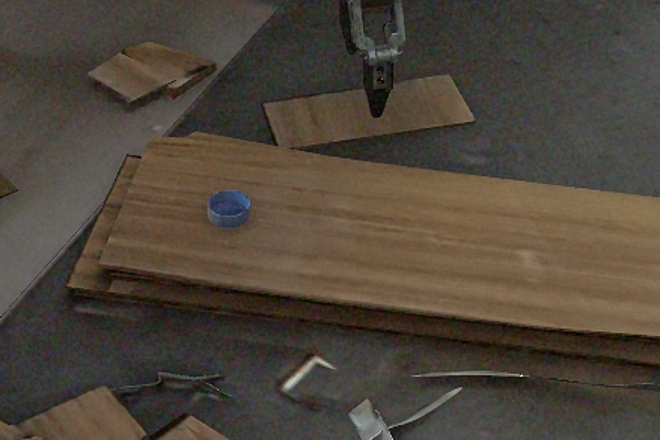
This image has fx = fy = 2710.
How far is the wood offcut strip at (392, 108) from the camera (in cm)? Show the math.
Actual size ≈ 15.5 cm
Endpoints: (268, 127), (462, 98)
Size in the image = √((462 - 268)² + (127 - 98)²) = 196 px
Distance from the camera = focal length × actual size / size in the image = 2710 × 15.5 / 196 = 214.3 cm
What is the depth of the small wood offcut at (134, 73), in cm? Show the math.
Actual size ≈ 10.0 cm
Endpoints: (90, 78), (216, 64)
Size in the image = √((216 - 90)² + (78 - 64)²) = 127 px
Distance from the camera = focal length × actual size / size in the image = 2710 × 10.0 / 127 = 213.4 cm
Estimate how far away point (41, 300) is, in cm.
194.1
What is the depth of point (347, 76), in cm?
215.1
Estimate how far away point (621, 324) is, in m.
1.873
